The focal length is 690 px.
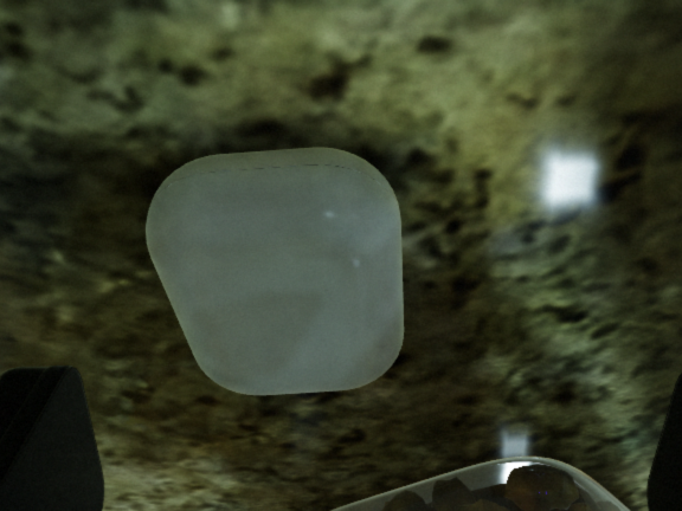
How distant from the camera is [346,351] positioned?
13.2 centimetres

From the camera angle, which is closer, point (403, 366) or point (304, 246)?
point (304, 246)

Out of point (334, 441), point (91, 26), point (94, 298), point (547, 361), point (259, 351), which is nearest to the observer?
point (91, 26)

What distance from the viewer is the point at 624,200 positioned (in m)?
0.134

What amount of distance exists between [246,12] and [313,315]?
0.170 ft

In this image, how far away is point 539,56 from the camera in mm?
110

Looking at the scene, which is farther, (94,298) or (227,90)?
(94,298)

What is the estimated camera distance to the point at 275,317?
0.124 meters

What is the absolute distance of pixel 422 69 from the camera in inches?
4.39

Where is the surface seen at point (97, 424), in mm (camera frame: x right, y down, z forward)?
(-69, 48, 197)

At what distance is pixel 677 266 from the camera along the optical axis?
0.150 metres

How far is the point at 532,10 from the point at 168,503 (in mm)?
203

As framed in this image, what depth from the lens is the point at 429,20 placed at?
10.5 cm

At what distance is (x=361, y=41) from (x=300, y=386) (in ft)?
0.229

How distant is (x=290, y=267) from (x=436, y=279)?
1.89 inches

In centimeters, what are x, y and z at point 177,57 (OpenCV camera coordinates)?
(-2.6, -3.1, 10.9)

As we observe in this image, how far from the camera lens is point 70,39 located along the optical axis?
107 mm
